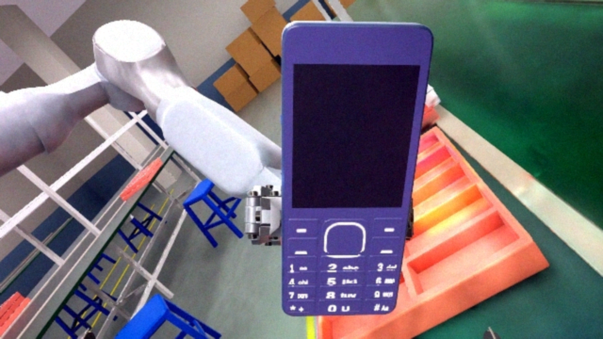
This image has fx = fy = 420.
What's the depth of the spot at (220, 111) in this frame, in centimetres?
51.4 cm.
Camera-wise, the spot at (197, 120) or the phone at pixel (352, 86), which is closer?
The phone at pixel (352, 86).
Checking: how far is the beige rail at pixel (542, 204) from my camera right now, in centimetres?
55.4 cm.
Give the depth of the spot at (279, 234) relative to the camera. I need it in centimetres.
20.6 cm.
What's the distance to the spot at (578, 82) from the camera position, in centimetres?
72.0 cm.
Roughly how far is the spot at (279, 234) from the phone at pixel (352, 86) in the actual scene, in centimetres?
8.7 cm.
Depth check: is the spot at (478, 230) in front of the spot at (378, 174) from the camera's point of view? Yes or no?
No.
How far from the camera would you say the spot at (462, 336) is, in centimetres?
49.0 cm.
